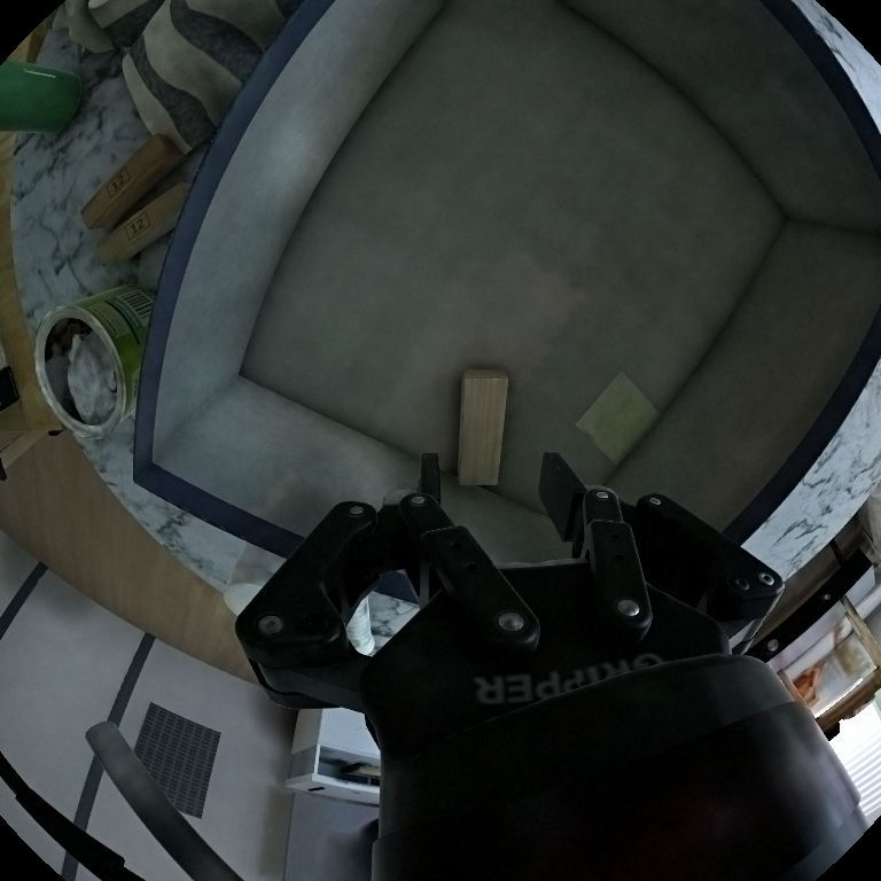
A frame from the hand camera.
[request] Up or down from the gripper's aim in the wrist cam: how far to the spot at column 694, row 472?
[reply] The vertical component of the spot at column 694, row 472's offset from the gripper axis, in the wrist image, is 2.1 centimetres down.
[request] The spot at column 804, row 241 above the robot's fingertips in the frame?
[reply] Yes.
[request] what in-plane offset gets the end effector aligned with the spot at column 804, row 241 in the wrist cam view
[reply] The alignment correction needed for the spot at column 804, row 241 in the tool frame is 22.0 centimetres to the right and 13.7 centimetres up.
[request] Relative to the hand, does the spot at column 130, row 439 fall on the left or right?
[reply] To center on the spot at column 130, row 439, the arm must translate left.
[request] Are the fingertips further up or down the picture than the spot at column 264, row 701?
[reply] The fingertips are further up in the picture.
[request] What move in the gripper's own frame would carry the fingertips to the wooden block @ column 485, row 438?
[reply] The hand-frame displacement from the fingertips to the wooden block @ column 485, row 438 is 1.0 centimetres to the right, 1.3 centimetres down and 6.9 centimetres forward.
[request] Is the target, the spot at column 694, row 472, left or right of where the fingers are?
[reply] With respect to the fingers, the spot at column 694, row 472 is located on the right.
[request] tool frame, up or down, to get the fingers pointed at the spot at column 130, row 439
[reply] In the gripper frame, pointing straight at the spot at column 130, row 439 requires the gripper to move down.
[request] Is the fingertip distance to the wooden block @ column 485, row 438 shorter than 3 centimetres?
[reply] No.
